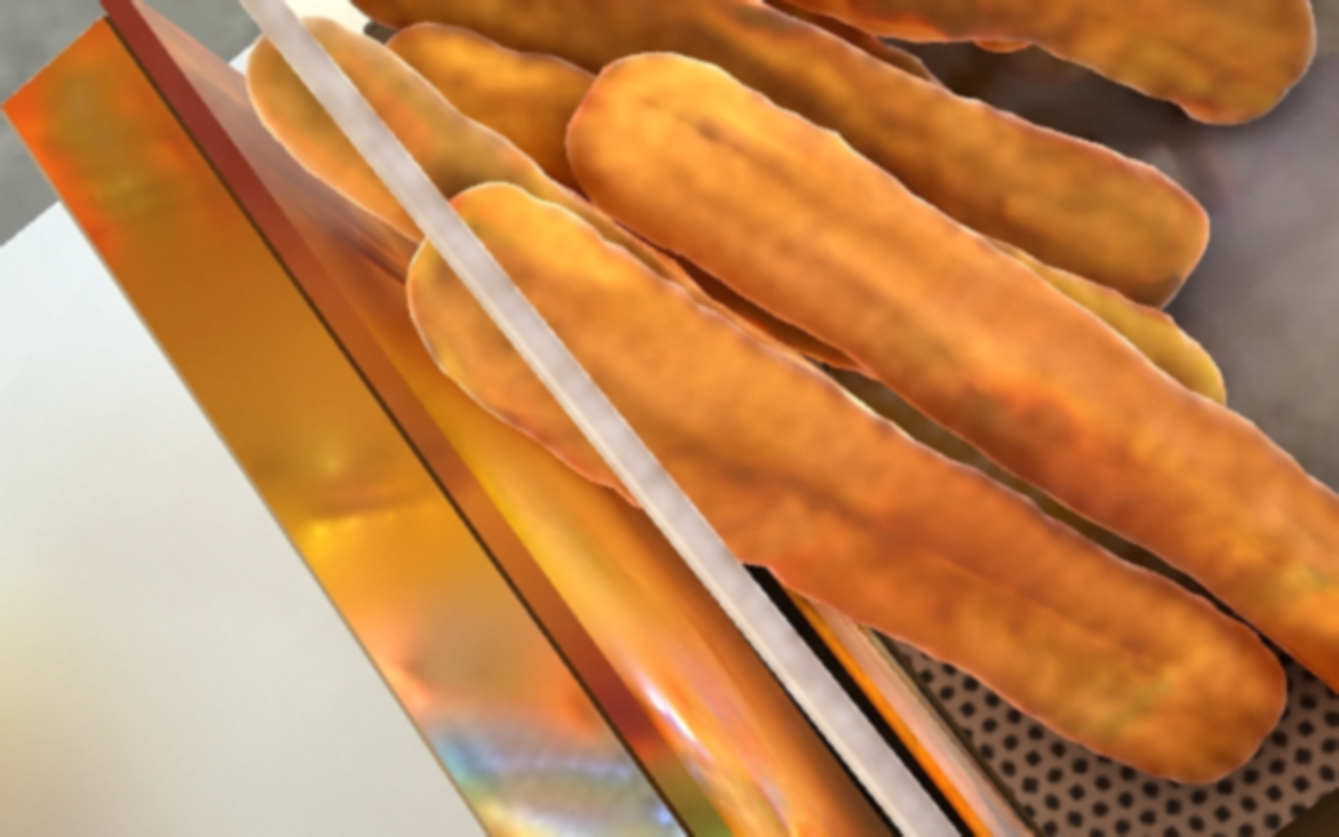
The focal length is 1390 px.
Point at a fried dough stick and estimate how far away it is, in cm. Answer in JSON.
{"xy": [1086, 442], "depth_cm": 31.3}
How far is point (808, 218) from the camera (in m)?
0.302
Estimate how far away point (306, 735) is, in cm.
45.6
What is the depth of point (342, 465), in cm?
28.3
